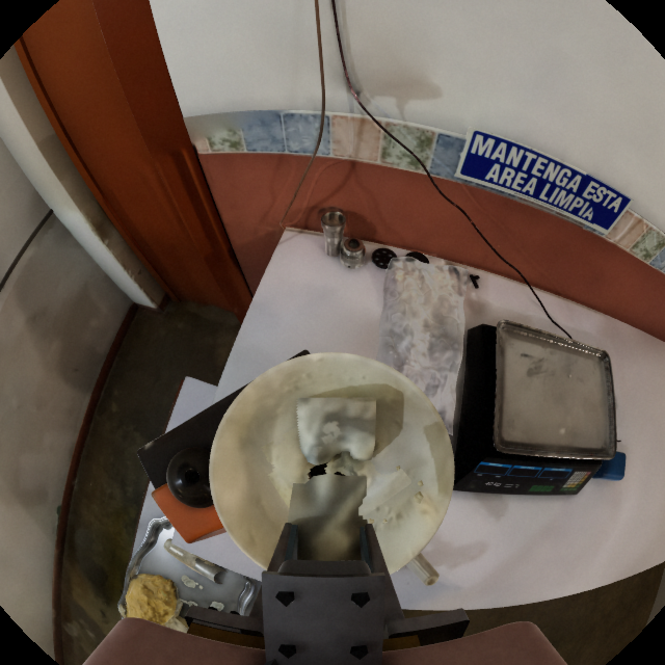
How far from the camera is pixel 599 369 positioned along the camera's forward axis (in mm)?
453

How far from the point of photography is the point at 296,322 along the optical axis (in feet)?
2.038

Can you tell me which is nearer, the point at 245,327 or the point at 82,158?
the point at 245,327

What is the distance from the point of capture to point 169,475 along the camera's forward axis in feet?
0.864

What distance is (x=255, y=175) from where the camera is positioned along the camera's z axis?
0.621 m

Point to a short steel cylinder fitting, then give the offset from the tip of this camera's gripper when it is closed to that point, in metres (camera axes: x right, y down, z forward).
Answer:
[348, 249], offset (0.038, -0.296, 0.506)

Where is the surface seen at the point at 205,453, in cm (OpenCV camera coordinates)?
(-14.1, 13.4, 28.9)

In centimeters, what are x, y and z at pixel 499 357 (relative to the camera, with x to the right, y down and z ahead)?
(28.5, 4.4, 45.1)

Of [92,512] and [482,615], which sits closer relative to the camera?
[482,615]

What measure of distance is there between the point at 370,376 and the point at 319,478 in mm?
120

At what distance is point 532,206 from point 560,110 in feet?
0.745

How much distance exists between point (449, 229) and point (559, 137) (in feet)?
1.114

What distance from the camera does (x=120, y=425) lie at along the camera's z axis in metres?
1.365

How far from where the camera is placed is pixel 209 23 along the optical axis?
28.2 centimetres

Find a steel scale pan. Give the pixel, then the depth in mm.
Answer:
(570, 377), 447 mm

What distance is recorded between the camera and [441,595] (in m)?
0.373

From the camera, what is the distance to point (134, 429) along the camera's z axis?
135.9 centimetres

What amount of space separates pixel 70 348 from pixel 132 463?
0.726 metres

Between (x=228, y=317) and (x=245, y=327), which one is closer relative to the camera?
(x=245, y=327)
